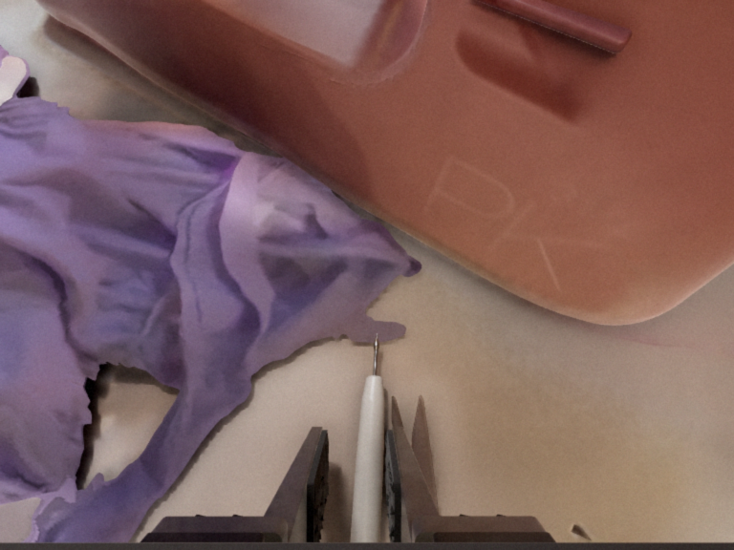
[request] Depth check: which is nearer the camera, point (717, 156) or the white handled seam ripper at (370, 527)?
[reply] Point (717, 156).
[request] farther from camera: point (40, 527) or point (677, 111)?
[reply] Point (40, 527).
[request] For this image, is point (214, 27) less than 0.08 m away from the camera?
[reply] No.
